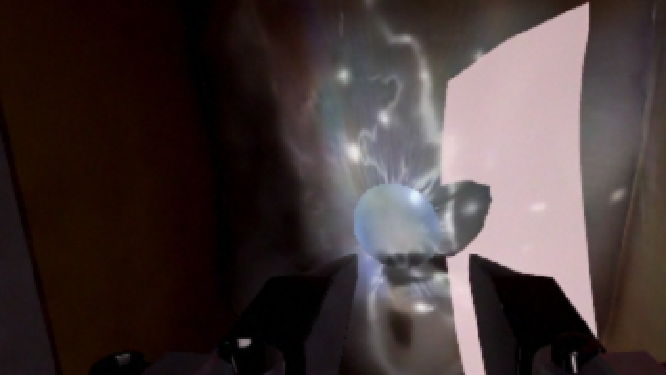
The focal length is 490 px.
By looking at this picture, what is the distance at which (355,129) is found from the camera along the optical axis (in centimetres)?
37.7

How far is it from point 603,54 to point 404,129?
15.2cm

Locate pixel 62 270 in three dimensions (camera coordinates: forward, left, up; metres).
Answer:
(0.344, 0.165, -0.054)

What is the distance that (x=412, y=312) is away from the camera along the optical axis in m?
0.41

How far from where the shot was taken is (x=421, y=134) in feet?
1.15

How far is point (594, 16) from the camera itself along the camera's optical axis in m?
0.33

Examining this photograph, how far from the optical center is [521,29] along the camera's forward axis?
0.34m

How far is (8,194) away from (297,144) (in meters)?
0.71

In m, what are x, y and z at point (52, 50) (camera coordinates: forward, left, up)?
(0.329, 0.160, 0.080)

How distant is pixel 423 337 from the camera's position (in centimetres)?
41.8

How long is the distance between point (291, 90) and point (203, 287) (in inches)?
8.41

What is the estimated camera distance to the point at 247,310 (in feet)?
0.27

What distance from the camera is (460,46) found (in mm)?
342

